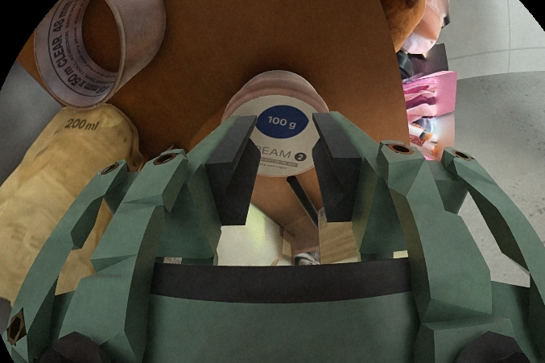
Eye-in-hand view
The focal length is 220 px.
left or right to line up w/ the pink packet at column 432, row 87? right
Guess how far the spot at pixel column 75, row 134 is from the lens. 104 mm
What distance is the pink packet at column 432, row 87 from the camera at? 311 mm
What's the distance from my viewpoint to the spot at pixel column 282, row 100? 104 mm
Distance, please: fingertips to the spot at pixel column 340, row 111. 92 mm
